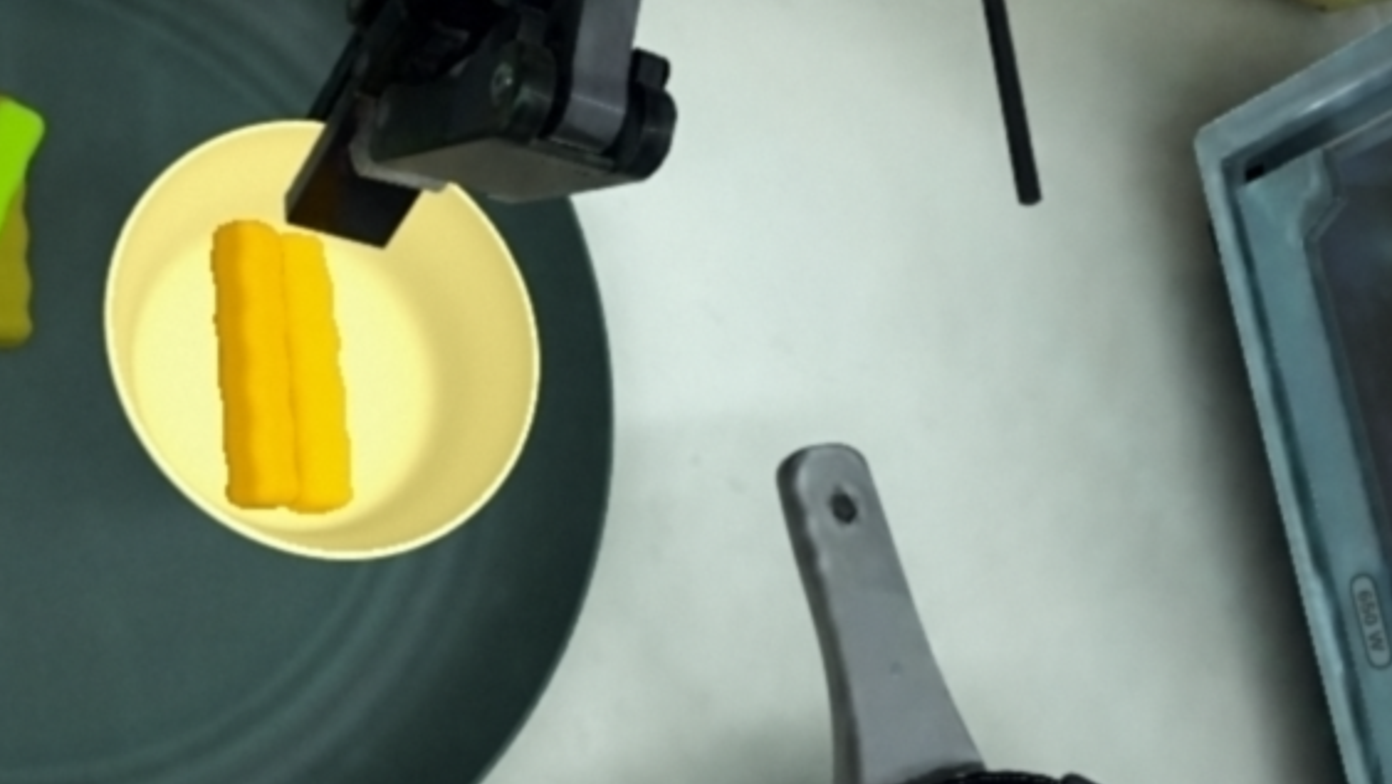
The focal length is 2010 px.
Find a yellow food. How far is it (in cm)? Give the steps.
Location: (246, 416)
Edge pixels: (243, 220), (263, 509)
Size in pixels = sqrt((263 - 243)**2 + (509 - 220)**2) = 290 px
Real size ~ 5.4 cm
Distance from the camera = focal length * real size / size in pixels = 2010 * 5.4 / 290 = 37.4 cm
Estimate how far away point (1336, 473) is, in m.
0.522
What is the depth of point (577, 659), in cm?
46.0
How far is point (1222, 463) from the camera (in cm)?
57.5
